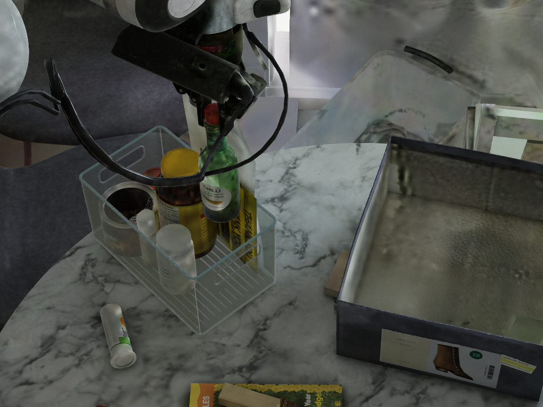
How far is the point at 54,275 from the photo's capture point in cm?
170.5

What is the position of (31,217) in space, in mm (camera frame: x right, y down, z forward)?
(-433, 25, 2196)

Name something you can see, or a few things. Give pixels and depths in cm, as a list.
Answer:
- clear box (209, 292): 157.7 cm

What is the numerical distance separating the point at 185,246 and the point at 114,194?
0.18m

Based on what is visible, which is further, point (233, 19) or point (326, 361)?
point (326, 361)

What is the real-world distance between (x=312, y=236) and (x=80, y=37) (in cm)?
97.6

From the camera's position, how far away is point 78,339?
1.63m

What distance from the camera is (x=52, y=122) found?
2.33 metres

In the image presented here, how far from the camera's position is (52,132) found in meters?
2.32

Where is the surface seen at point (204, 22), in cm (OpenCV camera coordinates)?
(-7.1, -19.1, 128.3)

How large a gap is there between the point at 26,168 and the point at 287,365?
0.86 meters

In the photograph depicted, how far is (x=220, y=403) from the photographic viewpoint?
154.4cm

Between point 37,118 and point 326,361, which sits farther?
point 37,118

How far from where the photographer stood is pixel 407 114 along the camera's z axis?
2894 mm

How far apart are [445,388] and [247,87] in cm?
54.2

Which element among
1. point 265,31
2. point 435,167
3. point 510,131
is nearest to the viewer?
point 435,167

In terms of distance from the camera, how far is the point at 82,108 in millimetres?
2353

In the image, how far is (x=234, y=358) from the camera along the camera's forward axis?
1606 millimetres
